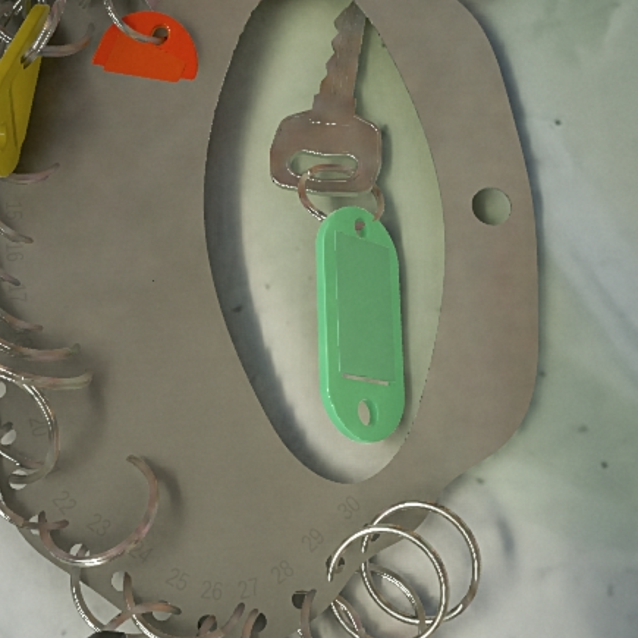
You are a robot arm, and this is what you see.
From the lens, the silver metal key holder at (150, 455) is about 20 cm away.
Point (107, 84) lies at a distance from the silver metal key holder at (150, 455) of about 8 cm.
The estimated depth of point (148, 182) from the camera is 22 cm.
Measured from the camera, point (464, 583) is 21 cm away.
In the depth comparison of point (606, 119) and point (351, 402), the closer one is point (351, 402).
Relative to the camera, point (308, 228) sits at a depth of 23 cm.
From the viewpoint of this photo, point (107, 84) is 22 cm away.
